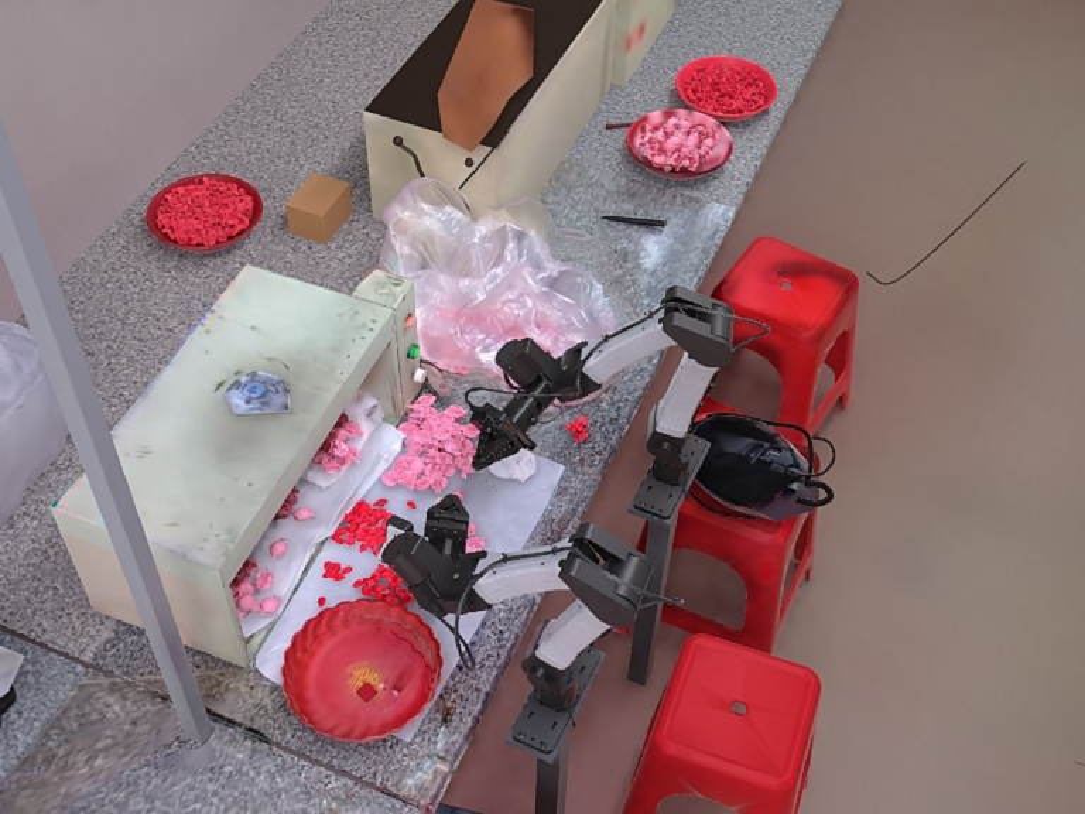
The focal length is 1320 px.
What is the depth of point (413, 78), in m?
2.719
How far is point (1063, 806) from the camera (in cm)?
277.2
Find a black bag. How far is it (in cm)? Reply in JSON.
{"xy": [749, 450], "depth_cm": 266.0}
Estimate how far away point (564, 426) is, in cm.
248.1
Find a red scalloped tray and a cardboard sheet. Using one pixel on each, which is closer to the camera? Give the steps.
Red scalloped tray: at (318, 655), depth ≈ 213.6 cm
Cardboard sheet: at (497, 38), depth ≈ 281.2 cm
Compare the depths: 213.6 < 281.2
Closer: red scalloped tray
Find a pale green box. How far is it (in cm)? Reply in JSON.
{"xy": [321, 337], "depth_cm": 222.6}
